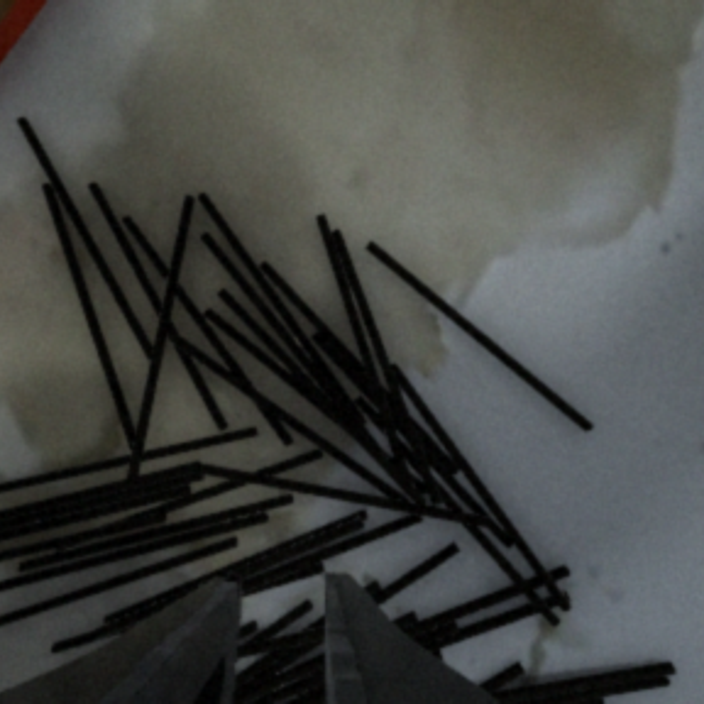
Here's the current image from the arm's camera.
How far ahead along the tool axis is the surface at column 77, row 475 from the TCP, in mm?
85

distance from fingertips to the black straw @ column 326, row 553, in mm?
86

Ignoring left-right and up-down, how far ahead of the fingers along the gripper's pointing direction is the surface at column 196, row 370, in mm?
89

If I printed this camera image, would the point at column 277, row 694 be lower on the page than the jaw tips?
yes

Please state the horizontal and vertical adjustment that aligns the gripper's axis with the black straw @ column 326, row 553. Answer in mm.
9 to the right, 38 down

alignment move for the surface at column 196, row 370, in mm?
44 to the left, 33 up

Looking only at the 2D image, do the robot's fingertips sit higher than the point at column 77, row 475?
no

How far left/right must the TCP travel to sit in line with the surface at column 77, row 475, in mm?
93 to the left

